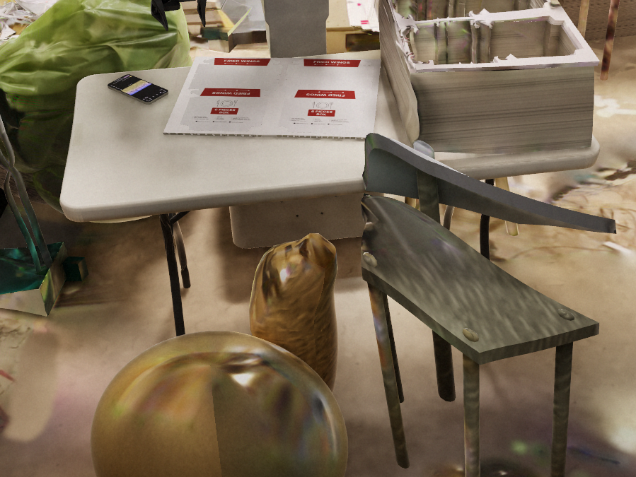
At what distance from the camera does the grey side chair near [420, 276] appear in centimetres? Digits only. 183
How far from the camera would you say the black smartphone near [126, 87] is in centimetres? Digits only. 231
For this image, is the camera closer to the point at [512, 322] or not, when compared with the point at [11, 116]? yes
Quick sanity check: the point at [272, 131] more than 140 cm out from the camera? yes
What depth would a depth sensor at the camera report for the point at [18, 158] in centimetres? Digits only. 278
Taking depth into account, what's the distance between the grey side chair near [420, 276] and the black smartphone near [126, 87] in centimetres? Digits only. 99
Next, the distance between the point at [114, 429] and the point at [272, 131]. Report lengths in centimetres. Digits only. 78
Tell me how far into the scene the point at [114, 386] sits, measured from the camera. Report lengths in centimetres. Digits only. 194
